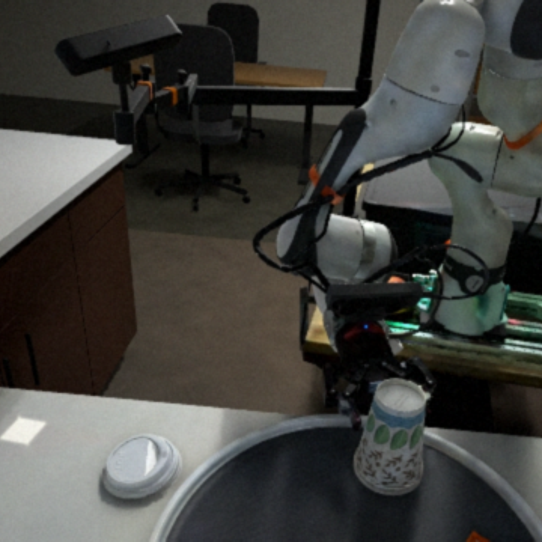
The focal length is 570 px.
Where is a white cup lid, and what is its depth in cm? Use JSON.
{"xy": [148, 473], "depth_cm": 68.4}
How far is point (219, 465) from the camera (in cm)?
70.8
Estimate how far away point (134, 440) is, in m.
0.730
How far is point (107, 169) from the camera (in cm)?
178.0
